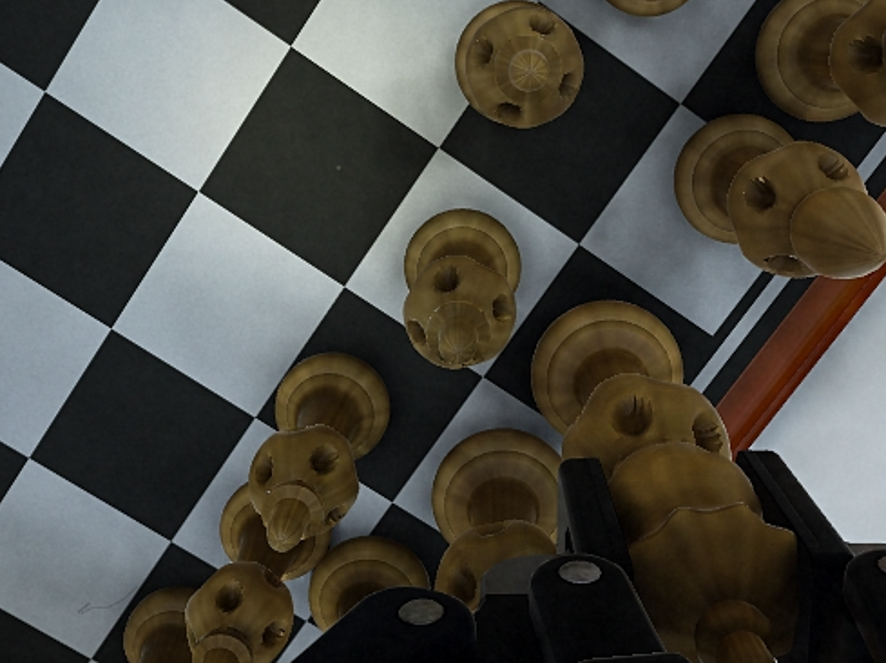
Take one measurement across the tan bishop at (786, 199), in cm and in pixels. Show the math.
Physical size ≈ 2.5 cm
Opposite edges: (754, 264), (815, 143)
Apparent size = sqrt((815 - 754)^2 + (264 - 143)^2) = 136 px
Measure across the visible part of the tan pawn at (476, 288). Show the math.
Physical size ≈ 2.1 cm
Opposite edges: (407, 287), (516, 290)
Apparent size = sqrt((516 - 407)^2 + (290 - 287)^2) = 109 px
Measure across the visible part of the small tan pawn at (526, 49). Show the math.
Physical size ≈ 2.2 cm
Opposite edges: (491, 119), (547, 8)
Apparent size = sqrt((547 - 491)^2 + (119 - 8)^2) = 124 px
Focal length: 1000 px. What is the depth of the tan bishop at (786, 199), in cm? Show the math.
Depth = focal length * physical size / apparent size = 1000 * 2.5 / 136 = 18.4 cm
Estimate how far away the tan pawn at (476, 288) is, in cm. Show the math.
Depth = focal length * physical size / apparent size = 1000 * 2.1 / 109 = 19.3 cm
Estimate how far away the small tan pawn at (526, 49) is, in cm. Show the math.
Depth = focal length * physical size / apparent size = 1000 * 2.2 / 124 = 17.7 cm
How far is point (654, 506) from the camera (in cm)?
14.2
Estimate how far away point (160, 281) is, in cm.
23.4
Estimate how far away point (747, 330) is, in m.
0.241
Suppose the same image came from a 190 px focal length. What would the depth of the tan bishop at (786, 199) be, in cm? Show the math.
Depth = focal length * physical size / apparent size = 190 * 2.5 / 136 = 3.5 cm
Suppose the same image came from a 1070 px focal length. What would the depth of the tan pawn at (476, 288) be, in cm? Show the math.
Depth = focal length * physical size / apparent size = 1070 * 2.1 / 109 = 20.6 cm
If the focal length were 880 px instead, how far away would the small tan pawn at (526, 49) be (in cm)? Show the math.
Depth = focal length * physical size / apparent size = 880 * 2.2 / 124 = 15.6 cm
